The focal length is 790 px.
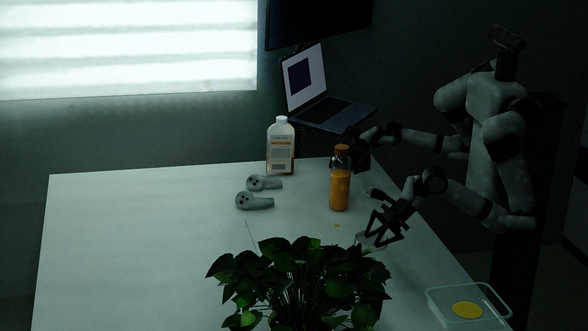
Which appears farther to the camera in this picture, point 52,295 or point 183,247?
point 183,247

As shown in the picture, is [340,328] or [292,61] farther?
[292,61]

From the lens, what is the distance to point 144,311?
208.8 cm

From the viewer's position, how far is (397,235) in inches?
83.02

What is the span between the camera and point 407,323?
2073 mm

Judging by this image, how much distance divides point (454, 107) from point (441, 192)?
435 mm

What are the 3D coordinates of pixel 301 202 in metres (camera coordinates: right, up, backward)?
(0.024, -0.126, -2.704)

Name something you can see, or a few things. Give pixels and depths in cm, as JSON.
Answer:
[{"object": "handheld controller", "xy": [242, 201], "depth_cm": 262.2}, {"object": "green plant", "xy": [370, 304], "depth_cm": 183.2}, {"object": "laptop computer", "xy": [308, 85], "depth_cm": 317.4}, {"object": "clear glass container", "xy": [487, 305], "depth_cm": 215.1}]

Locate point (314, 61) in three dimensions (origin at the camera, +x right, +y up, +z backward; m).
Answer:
(0.085, 0.422, -3.213)

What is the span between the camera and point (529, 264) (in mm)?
2545

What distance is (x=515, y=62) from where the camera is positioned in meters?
2.27

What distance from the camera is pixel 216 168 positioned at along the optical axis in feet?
9.67

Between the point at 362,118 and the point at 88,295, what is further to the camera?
the point at 362,118

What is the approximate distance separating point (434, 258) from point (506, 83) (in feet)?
1.83

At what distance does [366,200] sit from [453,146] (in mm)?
348

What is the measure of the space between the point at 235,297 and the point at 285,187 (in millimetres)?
1076

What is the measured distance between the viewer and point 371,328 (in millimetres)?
1773

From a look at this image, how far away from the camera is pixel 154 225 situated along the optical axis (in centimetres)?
252.2
